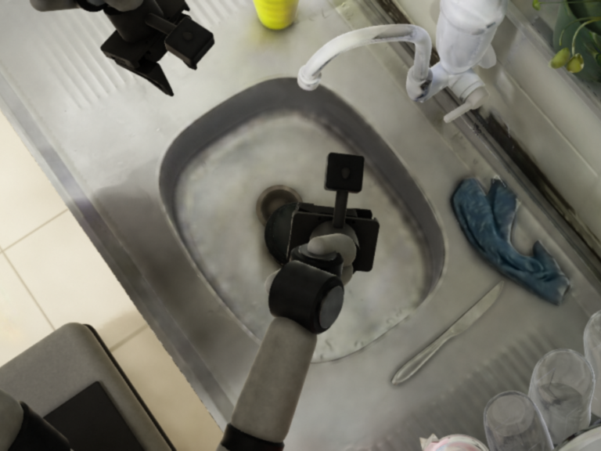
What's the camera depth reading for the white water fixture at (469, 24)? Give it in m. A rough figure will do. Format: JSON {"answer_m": 1.2}
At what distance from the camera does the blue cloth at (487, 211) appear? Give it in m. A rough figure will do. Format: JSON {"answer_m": 1.5}
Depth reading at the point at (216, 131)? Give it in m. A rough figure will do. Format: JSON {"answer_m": 1.6}
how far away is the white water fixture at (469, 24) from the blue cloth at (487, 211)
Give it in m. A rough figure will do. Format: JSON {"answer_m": 0.3}
